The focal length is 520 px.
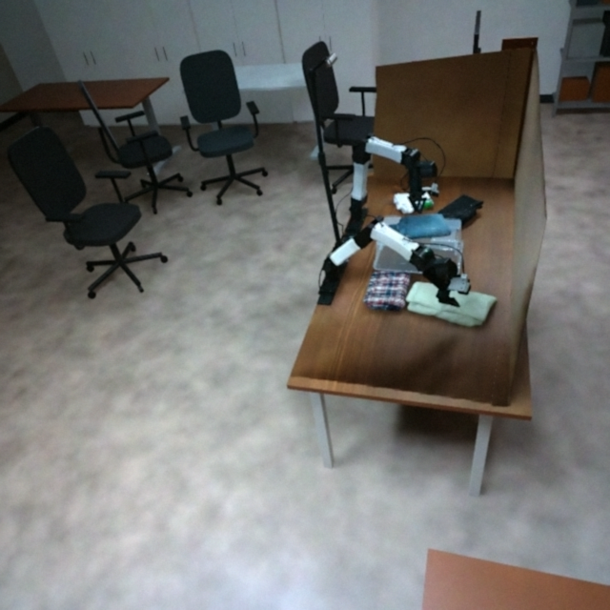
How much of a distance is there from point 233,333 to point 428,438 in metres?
1.392

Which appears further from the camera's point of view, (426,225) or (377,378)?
(426,225)

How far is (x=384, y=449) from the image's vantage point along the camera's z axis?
2.553 meters

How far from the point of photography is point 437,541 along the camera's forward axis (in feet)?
7.175

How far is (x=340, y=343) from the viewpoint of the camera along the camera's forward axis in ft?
6.883

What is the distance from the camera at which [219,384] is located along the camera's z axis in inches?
118.62

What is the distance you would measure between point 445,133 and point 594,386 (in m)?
1.541

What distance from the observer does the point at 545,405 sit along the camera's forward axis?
262.6 centimetres

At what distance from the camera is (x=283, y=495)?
2437 millimetres

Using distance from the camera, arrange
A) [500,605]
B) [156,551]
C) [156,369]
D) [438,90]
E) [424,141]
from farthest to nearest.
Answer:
[156,369]
[424,141]
[438,90]
[156,551]
[500,605]

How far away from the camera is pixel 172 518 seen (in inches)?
95.19

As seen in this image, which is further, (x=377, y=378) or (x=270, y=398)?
(x=270, y=398)

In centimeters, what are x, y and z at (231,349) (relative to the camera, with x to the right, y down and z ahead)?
(-45.6, 27.4, 322.2)

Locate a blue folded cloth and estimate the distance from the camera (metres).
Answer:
(419, 225), 2.363 metres

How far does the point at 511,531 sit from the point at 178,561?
1422 mm

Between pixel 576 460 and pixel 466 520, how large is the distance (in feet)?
1.978

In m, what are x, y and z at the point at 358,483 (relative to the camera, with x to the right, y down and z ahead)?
(0.251, 0.833, 2.433)

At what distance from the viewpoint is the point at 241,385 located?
9.797 feet
